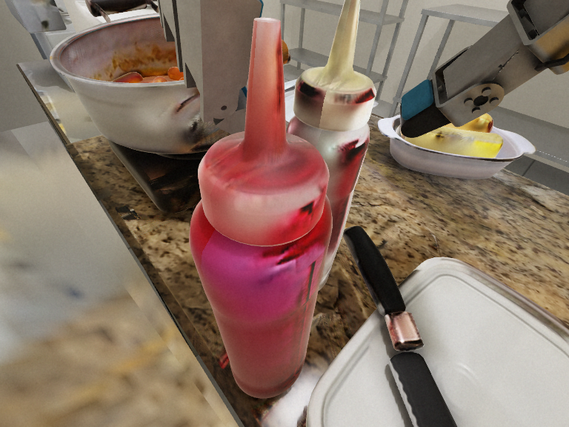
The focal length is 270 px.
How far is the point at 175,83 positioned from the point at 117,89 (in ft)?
0.190

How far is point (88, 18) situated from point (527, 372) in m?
0.894

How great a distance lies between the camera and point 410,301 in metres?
0.227

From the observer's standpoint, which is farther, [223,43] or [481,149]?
[481,149]

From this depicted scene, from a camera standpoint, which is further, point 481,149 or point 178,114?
point 481,149

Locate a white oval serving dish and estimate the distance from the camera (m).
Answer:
(513, 141), 0.438 m

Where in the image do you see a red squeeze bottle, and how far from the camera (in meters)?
(244,298), 0.102 meters

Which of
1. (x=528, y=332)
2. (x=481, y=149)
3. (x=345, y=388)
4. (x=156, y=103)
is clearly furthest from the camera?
(x=481, y=149)

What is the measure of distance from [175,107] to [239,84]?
0.185m

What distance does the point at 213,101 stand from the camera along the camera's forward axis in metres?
0.118

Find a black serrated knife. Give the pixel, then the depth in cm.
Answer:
(409,336), 18.9 cm

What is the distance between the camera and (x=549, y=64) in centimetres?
11.3

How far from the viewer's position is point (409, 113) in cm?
15.8

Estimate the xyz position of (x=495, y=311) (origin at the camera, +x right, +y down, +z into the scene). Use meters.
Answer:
(0.176, 0.082, 0.223)

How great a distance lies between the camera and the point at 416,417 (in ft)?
0.530

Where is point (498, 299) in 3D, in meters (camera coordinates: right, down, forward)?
(0.185, 0.075, 0.232)

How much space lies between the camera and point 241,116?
0.449 feet

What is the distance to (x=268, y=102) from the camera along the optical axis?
0.246 ft

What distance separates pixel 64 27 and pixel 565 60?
130.2 centimetres

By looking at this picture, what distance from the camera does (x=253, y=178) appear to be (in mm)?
82
